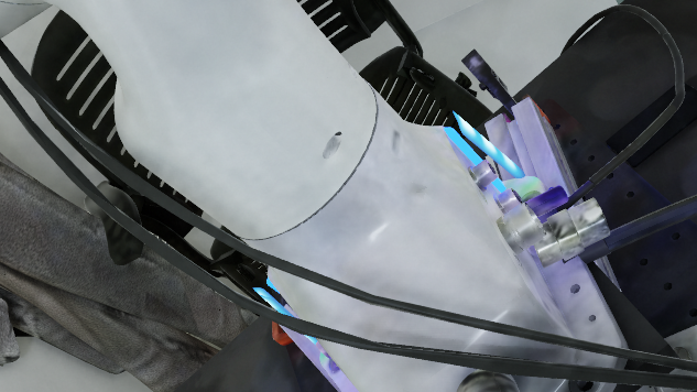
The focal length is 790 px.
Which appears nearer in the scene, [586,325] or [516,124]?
[586,325]

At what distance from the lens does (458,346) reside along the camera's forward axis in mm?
385

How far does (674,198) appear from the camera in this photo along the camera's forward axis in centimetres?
52.1

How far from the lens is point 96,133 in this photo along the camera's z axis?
3.791 ft

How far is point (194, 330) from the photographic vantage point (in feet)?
3.74

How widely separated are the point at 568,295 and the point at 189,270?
20.5 centimetres

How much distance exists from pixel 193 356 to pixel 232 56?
35.42 inches

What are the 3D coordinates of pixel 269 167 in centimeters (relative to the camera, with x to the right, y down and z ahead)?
(-3.7, -1.3, 36.8)

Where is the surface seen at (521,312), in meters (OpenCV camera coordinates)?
(0.085, 0.057, 0.383)

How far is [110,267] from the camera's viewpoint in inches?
41.86

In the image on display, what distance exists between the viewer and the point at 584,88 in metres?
0.64

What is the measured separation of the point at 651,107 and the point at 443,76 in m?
0.64

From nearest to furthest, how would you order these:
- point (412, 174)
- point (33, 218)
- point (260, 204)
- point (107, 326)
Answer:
point (260, 204) → point (412, 174) → point (33, 218) → point (107, 326)

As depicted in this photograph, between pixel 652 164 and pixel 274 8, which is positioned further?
pixel 652 164

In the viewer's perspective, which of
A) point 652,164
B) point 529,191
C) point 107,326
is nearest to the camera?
point 529,191

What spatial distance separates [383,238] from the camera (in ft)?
1.31

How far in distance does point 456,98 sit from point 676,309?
72.2 cm

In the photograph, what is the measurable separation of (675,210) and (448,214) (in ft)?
0.43

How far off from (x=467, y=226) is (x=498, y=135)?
194mm

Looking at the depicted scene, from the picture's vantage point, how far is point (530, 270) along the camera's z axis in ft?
1.39

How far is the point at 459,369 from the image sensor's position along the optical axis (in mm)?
385

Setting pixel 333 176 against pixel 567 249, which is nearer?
pixel 333 176

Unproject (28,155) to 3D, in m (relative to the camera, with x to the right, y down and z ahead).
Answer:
(-0.471, -0.058, 1.184)
